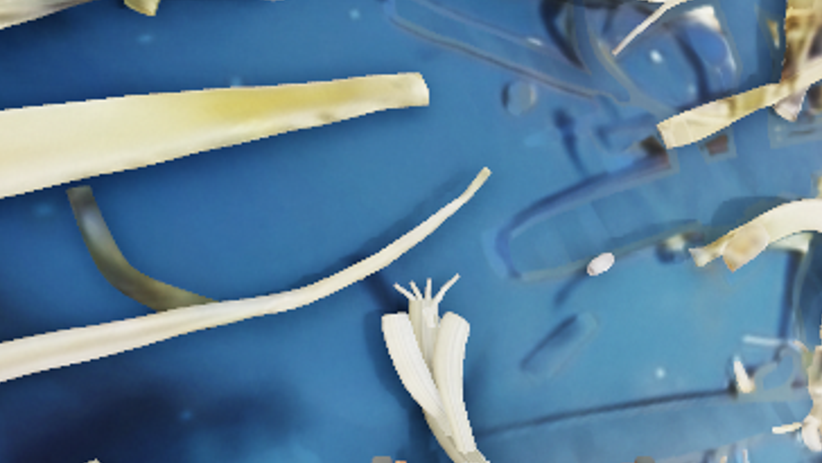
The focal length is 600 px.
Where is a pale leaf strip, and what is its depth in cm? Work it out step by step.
Location: (138, 127)
Opposite edges: (15, 108), (29, 191)
Size in the image = √((29 - 15)² + (191 - 108)²) = 84 px
Real size ≈ 2.1 cm
Depth = focal length · real size / size in the image = 600 · 2.1 / 84 = 15.0 cm
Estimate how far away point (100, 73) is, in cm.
16.9
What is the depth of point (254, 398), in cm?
17.4
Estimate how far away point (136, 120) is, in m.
0.16
